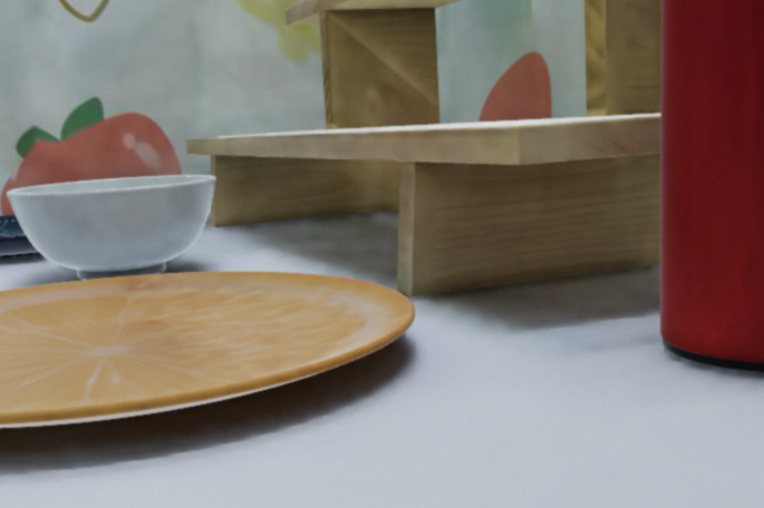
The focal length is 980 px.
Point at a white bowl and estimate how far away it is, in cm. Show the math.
Location: (56, 214)
Edges: (25, 235), (206, 220)
Apparent span = √((206 - 25)² + (235 - 220)²) = 182 px
Actual span ≈ 9.3 cm
Depth = focal length × actual span / apparent span = 980 × 9.3 / 182 = 50.1 cm
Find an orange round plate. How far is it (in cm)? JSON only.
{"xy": [115, 367], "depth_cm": 30.9}
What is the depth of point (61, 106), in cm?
86.2
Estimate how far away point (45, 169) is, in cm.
86.3
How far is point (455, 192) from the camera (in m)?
0.42
